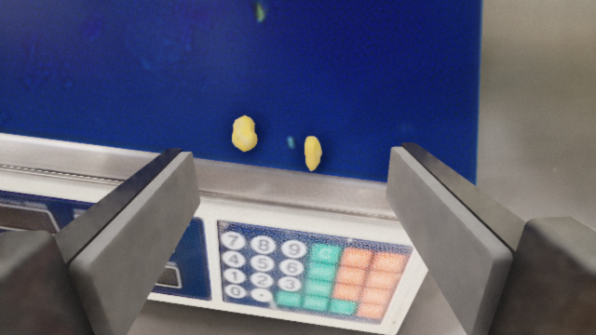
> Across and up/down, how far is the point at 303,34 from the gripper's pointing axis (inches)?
Right 0.2 in, then up 1.6 in.
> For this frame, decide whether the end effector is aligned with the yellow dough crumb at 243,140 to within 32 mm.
Yes.
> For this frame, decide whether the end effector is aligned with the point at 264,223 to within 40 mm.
No.
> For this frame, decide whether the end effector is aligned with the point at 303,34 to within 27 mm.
No.
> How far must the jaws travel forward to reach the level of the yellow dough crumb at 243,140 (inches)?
1.5 in.
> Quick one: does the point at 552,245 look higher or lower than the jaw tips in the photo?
Lower.
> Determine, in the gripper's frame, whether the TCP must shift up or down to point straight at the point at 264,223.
Down.
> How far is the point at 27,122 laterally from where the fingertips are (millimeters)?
Left 121 mm.
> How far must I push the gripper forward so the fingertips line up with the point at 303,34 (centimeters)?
7.1 cm.
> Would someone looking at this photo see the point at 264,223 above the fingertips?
No.
